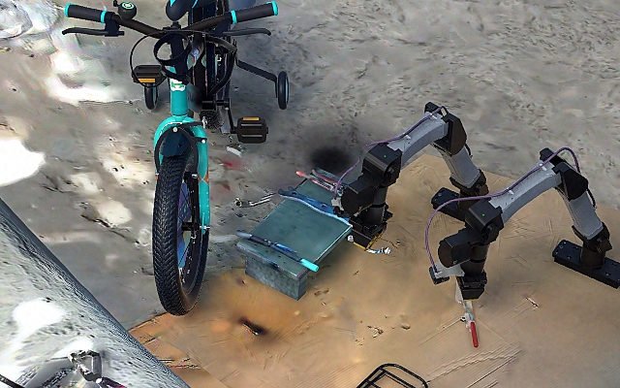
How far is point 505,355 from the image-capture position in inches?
175.58

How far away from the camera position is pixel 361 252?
15.469 ft

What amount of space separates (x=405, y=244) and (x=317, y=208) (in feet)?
0.861

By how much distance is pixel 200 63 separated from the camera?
4698 mm

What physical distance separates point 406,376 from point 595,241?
61.8cm

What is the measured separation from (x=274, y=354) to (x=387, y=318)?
0.313m

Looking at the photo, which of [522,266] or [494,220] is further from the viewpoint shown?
[522,266]

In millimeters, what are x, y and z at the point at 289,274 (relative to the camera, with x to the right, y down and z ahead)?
(-51, 196, 4487)

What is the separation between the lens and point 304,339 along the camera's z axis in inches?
175.65

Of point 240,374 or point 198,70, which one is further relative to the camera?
point 198,70

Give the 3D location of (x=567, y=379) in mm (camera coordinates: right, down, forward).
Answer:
(621, 448, 4409)

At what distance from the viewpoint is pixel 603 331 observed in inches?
178.88

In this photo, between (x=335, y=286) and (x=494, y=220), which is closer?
(x=494, y=220)

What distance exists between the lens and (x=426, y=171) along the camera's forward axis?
498.2 cm

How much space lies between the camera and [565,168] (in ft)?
14.188

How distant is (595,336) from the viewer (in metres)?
4.529

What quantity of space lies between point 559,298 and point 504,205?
0.435 metres

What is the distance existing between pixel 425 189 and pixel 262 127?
483 millimetres

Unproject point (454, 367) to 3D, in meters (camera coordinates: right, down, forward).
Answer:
(0.351, 0.419, 4.420)

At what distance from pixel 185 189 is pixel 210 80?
0.434 m

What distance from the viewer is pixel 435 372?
4.401 metres
